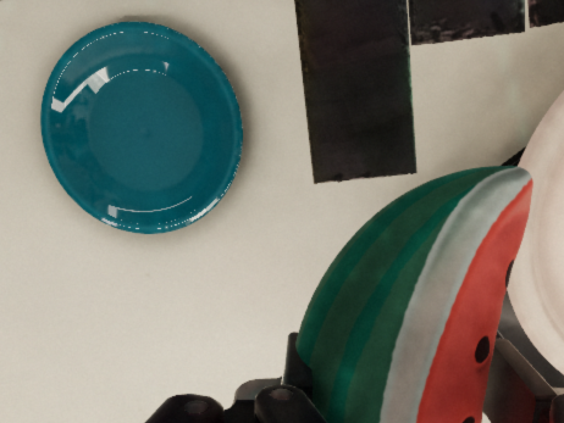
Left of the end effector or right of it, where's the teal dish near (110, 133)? The teal dish? left.
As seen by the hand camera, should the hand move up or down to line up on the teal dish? Nudge it up.
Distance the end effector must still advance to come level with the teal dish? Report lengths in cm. 11 cm along the approach axis.
